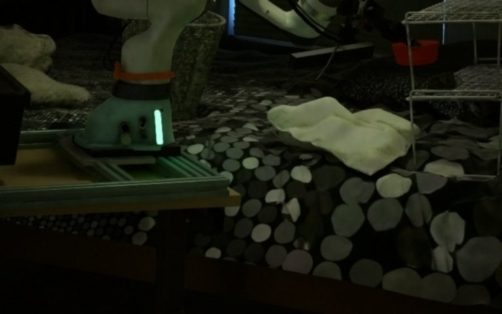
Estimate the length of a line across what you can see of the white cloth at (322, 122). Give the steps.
Actual size ≈ 33.8 cm
Edge pixels: (277, 106), (406, 153)
Size in the image = sqrt((406 - 277)^2 + (153 - 106)^2) = 137 px
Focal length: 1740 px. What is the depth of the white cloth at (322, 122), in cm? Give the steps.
Distance from the camera = focal length * actual size / size in the image = 1740 * 33.8 / 137 = 429.3 cm
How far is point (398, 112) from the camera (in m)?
4.660
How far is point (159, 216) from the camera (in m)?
4.003
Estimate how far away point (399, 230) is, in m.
3.958
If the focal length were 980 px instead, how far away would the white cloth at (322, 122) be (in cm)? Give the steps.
Distance from the camera = focal length * actual size / size in the image = 980 * 33.8 / 137 = 241.8 cm
